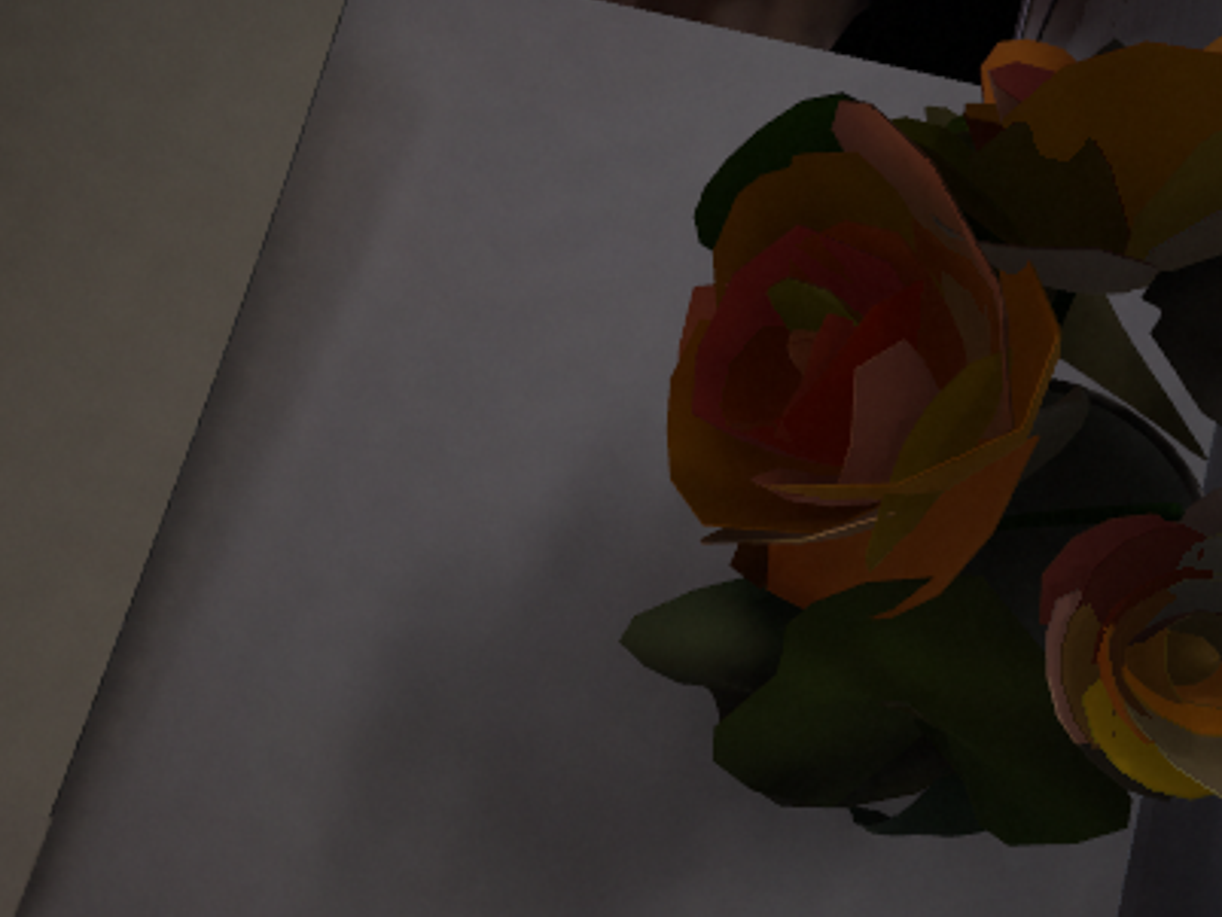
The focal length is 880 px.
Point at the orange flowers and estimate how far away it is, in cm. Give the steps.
Position in the image: (961, 522)
Edge pixels: (986, 831), (1125, 46)
Apparent span = sqrt((1125 - 986)**2 + (831 - 46)**2) = 797 px
Actual span ~ 9.3 cm
Distance = focal length * actual span / apparent span = 880 * 9.3 / 797 = 10.3 cm
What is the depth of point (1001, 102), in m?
0.103
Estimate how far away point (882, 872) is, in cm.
21.2
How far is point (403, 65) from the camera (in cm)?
27.0
